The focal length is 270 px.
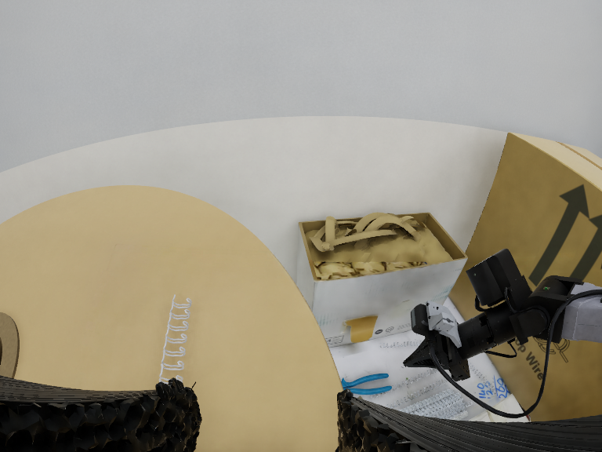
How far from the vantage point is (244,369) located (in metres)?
0.124

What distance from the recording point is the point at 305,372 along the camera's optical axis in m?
0.124

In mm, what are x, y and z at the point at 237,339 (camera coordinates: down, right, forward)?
(63, -35, 139)

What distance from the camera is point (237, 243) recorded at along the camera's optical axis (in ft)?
0.675

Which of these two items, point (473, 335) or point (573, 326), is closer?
point (573, 326)

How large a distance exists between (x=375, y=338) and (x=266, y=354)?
0.529m

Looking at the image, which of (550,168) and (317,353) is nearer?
(317,353)

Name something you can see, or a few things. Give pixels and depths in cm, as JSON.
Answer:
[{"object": "blue handled pliers", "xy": [385, 376], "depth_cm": 48.5}]

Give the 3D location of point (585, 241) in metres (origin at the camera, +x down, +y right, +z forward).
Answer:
(0.025, 0.466, 0.268)

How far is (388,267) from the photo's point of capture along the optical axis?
18.40 inches

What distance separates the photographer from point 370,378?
0.485 meters

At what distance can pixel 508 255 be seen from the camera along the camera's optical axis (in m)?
0.295

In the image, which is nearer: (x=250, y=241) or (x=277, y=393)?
(x=277, y=393)

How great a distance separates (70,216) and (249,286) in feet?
0.810

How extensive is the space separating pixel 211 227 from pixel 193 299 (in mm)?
77

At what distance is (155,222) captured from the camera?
0.743 feet

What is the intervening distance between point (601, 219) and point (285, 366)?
498 mm

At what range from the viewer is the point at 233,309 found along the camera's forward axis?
155mm
